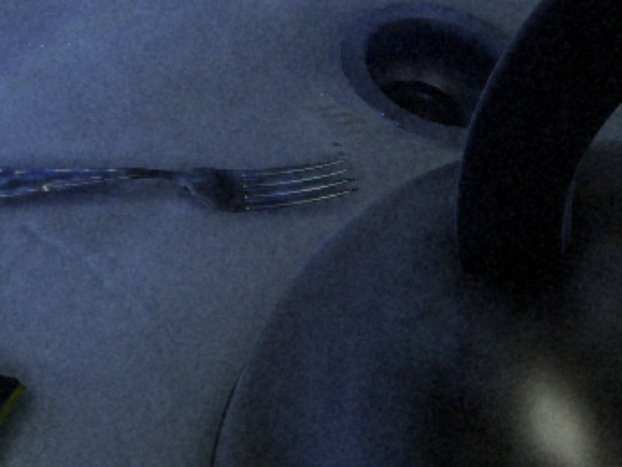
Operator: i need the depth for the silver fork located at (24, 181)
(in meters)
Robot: 0.235 meters
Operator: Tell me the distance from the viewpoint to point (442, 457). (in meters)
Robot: 0.109 meters
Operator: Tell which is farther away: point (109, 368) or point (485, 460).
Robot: point (109, 368)
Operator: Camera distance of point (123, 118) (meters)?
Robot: 0.276 meters
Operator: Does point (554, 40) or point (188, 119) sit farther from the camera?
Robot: point (188, 119)
